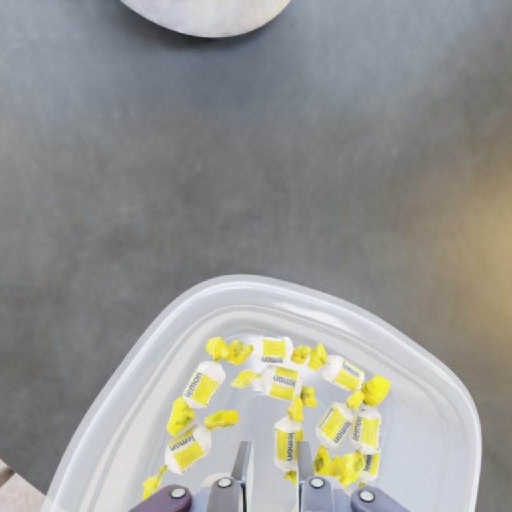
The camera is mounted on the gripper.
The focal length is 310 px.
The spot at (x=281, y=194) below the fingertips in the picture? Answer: No.
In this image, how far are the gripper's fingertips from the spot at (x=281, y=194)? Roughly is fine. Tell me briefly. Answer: 6 inches.
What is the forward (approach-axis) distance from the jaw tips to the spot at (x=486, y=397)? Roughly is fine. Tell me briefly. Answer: 2 inches ahead.
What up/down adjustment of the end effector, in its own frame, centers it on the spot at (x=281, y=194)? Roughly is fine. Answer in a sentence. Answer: Shift 6 inches up.
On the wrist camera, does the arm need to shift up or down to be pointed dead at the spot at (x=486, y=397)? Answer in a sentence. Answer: Go up.
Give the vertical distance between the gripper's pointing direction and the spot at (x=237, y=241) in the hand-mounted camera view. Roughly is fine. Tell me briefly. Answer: A correction of 5 inches up.
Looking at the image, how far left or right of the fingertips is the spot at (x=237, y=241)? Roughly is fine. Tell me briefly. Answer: Roughly 1 inch to the left.
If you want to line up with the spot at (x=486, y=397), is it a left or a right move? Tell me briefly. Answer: Right for the spot at (x=486, y=397).
